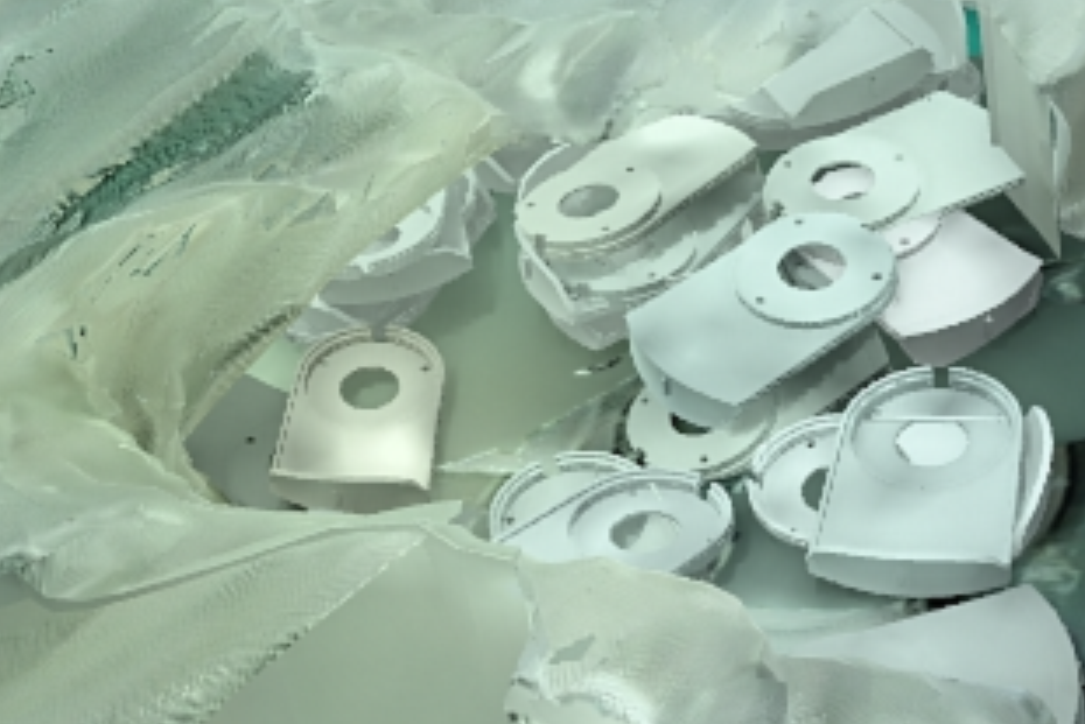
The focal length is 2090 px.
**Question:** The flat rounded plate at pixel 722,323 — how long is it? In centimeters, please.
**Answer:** 9.1 centimeters

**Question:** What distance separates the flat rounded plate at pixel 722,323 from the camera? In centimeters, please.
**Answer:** 68.3 centimeters

